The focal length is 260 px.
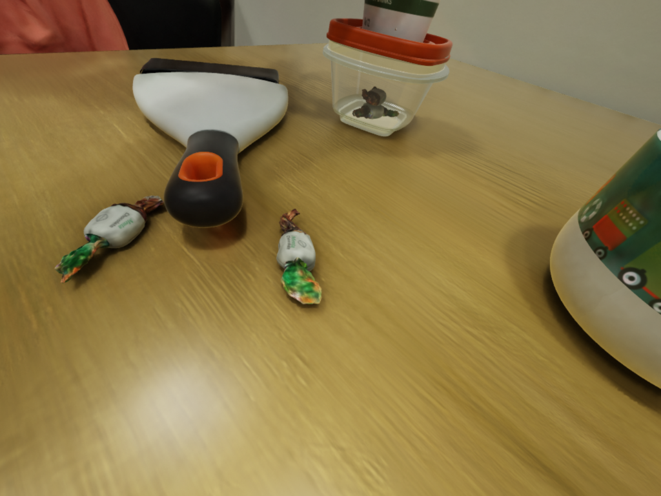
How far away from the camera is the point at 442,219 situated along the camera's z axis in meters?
0.200

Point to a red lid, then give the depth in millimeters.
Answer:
[428,48], 212 millimeters

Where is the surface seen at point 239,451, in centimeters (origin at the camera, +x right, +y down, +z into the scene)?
(-3.2, 7.2, 9.2)

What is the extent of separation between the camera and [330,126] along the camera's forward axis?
28.9 centimetres

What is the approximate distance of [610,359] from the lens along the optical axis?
0.137m

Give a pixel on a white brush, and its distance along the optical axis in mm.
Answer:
(205, 95), 227 mm

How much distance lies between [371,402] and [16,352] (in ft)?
0.470

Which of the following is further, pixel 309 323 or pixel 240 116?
pixel 240 116

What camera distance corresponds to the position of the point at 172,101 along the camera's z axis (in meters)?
0.218

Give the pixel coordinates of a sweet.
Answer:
(299, 252)

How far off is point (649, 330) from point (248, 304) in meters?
0.171

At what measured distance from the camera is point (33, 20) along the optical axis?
40.6 centimetres

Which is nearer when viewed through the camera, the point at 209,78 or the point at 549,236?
the point at 549,236

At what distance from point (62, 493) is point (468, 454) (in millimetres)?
137

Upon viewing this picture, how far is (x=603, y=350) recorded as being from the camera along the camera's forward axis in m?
0.140

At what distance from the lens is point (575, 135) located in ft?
1.240

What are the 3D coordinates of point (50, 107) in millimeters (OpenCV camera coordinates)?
(-253, -127, 236)

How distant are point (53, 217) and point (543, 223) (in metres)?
0.341

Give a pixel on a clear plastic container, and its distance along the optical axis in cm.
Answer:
[375,79], 23.6 cm

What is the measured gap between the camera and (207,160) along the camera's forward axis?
15.0cm

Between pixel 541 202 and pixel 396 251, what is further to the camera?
pixel 541 202
